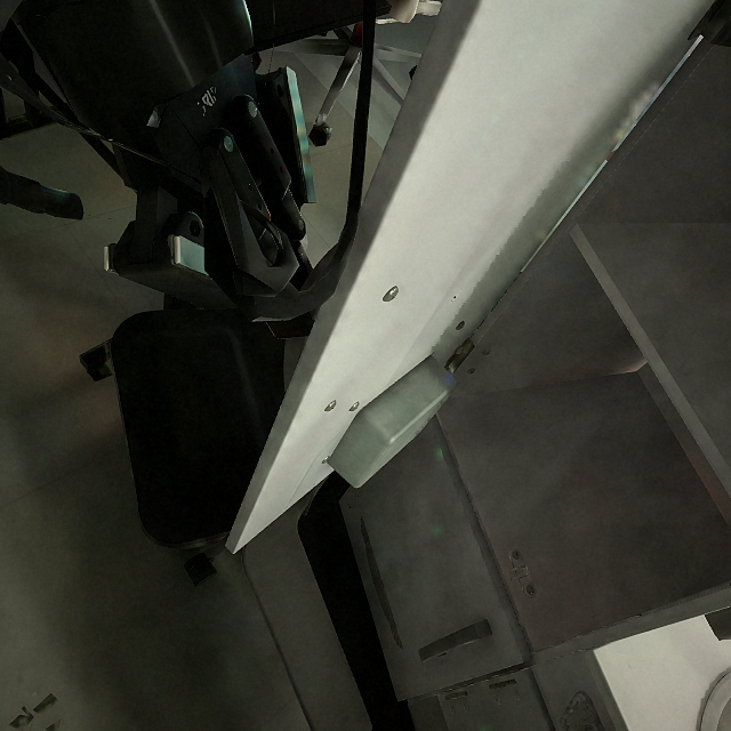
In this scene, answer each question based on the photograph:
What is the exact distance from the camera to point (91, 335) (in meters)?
1.402

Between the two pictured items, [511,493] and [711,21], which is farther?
[511,493]

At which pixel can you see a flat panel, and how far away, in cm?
[521,159], 25.3 cm

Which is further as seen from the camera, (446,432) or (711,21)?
(446,432)

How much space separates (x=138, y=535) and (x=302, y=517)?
1.697 ft

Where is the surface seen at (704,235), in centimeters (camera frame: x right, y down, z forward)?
(25.4, -9.7, 46.0)

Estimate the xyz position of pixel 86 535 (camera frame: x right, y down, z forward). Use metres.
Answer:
(-0.536, 0.326, 1.178)

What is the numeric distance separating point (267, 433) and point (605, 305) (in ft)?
2.305

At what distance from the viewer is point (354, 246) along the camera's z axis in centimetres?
20.7

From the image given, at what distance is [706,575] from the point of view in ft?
1.948

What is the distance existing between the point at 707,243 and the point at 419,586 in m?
0.425

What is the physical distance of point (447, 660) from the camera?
60.9 cm

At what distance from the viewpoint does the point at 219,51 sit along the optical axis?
0.638 ft

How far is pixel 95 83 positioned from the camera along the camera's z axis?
187mm

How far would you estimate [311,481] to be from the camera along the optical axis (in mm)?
485

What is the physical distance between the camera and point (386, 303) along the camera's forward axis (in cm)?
26.4

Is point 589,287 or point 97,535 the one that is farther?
point 97,535

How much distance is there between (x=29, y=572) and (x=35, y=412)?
327 millimetres
